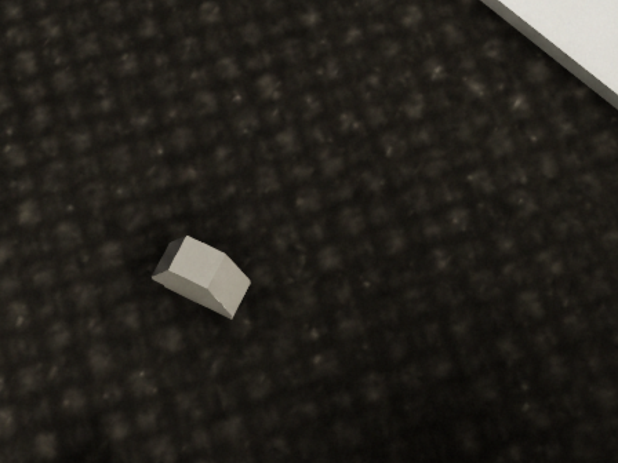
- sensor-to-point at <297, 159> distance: 277mm
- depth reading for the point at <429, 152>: 279mm
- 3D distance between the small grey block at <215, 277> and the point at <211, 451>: 43mm
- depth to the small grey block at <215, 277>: 241mm
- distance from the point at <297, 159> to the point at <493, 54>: 60mm
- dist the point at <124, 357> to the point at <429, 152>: 92mm
